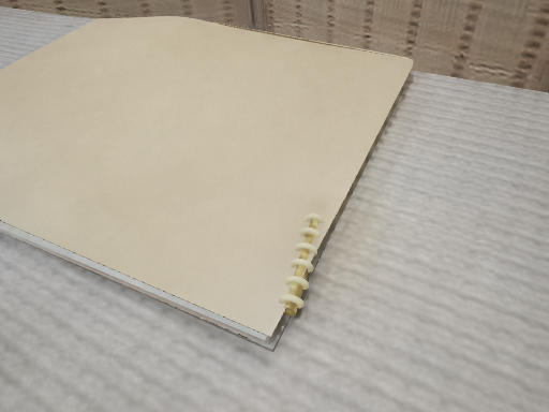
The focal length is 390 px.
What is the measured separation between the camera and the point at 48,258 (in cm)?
17.9

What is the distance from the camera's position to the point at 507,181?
187 mm

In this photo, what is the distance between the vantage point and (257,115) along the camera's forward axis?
230mm

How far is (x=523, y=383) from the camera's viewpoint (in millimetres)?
125

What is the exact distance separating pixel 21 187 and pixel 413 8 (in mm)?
444

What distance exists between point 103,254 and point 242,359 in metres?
0.077

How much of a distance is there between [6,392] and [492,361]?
0.168 metres

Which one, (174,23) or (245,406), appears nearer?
(245,406)

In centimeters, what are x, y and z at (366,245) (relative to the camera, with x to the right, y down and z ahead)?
(4.0, 1.7, 16.9)

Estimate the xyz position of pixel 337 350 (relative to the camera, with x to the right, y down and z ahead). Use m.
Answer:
(0.022, 0.051, 0.138)

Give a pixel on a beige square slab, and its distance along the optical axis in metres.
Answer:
[168, 136], 0.223 metres

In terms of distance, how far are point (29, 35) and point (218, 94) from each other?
25.1 centimetres

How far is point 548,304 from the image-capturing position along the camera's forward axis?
0.143m

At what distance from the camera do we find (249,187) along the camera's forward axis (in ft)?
0.626

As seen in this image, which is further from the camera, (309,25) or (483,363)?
(309,25)

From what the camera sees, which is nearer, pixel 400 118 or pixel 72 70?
pixel 400 118

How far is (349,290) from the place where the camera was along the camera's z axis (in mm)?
155

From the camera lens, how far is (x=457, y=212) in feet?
0.580
